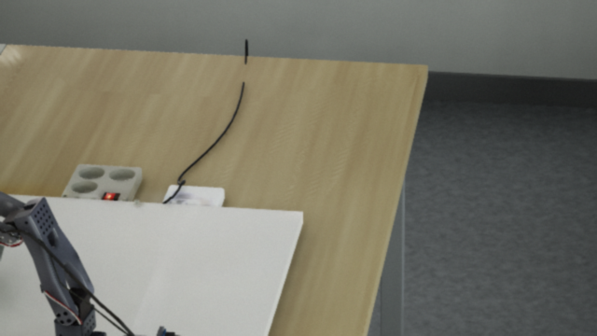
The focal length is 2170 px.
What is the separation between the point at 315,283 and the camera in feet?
9.448

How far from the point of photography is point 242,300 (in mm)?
2808

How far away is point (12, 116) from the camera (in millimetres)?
3352

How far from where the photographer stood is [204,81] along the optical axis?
11.340 ft

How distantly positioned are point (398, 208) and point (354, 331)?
0.802m

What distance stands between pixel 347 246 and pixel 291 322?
21.2 centimetres

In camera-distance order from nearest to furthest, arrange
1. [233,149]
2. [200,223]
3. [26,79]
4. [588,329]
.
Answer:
[200,223], [233,149], [26,79], [588,329]

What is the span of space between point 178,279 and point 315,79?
690 millimetres

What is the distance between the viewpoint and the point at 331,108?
3360 millimetres

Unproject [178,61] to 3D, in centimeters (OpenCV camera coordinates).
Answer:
(-19.5, -17.4, 352.9)

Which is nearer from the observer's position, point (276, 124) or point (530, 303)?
point (276, 124)

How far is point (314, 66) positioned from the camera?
3.502 m

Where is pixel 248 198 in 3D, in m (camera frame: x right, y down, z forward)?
(-0.071, 0.043, 3.098)

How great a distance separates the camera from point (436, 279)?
4366 millimetres

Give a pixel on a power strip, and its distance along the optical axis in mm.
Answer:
[86,182], 3112 mm

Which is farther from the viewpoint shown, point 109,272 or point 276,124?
point 276,124

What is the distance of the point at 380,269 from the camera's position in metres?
2.925

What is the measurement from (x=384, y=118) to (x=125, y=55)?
0.484 m
